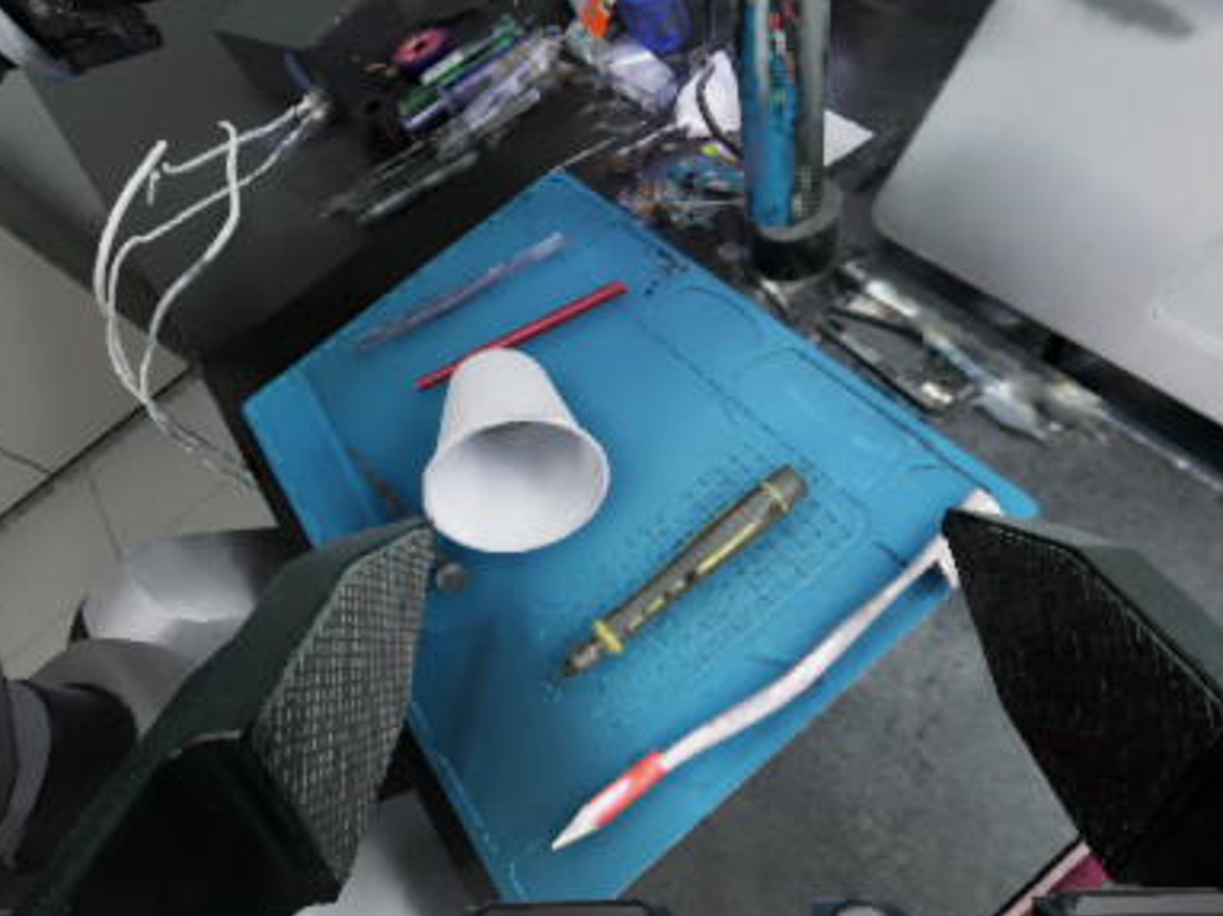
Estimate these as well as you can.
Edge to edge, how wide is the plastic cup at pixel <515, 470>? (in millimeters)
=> Approximately 65 millimeters.
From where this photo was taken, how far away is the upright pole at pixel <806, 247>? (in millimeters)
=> Approximately 282 millimeters.
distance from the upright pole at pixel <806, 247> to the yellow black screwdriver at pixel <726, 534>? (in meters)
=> That's roughly 0.142 meters.
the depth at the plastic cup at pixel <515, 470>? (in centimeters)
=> The camera is 28.7 centimeters from the plastic cup at pixel <515, 470>.
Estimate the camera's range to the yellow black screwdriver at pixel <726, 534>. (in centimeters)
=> That's 23.5 centimeters.
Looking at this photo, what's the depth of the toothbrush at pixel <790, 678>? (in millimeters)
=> The toothbrush at pixel <790, 678> sits about 212 millimeters away.
